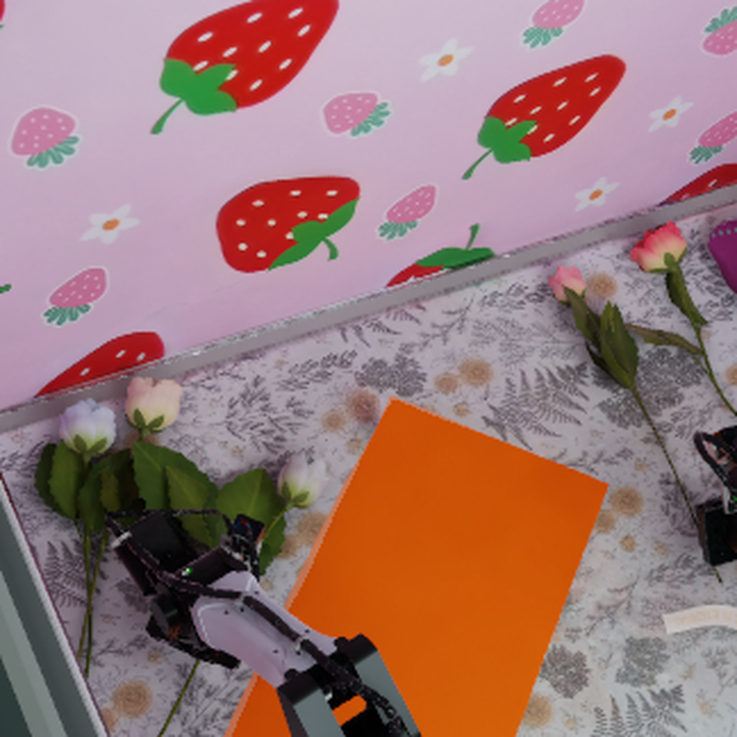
The ribbon at 688,622 is at a depth of two hundred twenty-three centimetres.
The spot at 89,358 has a depth from the camera of two hundred twenty-eight centimetres.
The spot at 390,94 and the ribbon at 688,622 sit about sixty-eight centimetres from each other.
